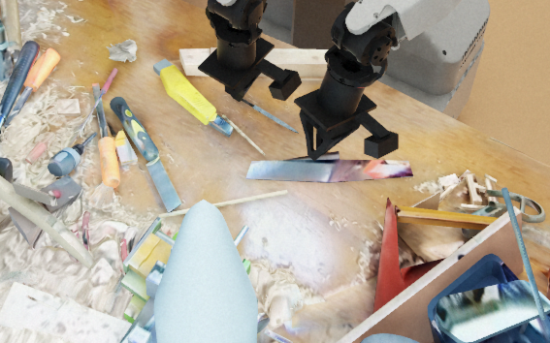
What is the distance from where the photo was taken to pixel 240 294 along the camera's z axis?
1119mm

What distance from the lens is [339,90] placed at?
1.50m

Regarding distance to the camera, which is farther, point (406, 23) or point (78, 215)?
point (78, 215)

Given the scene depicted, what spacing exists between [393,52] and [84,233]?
3.217 ft

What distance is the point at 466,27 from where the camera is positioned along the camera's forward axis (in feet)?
7.74

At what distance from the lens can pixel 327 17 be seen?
215.0 cm

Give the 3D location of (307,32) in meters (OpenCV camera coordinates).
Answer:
(0.063, -0.274, 2.215)

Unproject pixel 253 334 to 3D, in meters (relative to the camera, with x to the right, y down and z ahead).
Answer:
(-0.023, 0.173, 1.196)

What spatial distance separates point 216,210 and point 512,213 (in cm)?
44.9

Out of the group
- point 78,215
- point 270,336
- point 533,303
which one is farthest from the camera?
point 78,215

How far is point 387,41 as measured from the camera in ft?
4.72

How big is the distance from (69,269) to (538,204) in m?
0.67

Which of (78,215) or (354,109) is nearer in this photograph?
(354,109)

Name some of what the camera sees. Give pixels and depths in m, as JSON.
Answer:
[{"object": "dark blue container", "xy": [483, 308], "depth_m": 1.405}]

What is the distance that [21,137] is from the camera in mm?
1699

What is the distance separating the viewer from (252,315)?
1.17 metres

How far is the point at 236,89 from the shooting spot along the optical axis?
164.2 cm

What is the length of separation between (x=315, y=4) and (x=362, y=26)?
0.73m
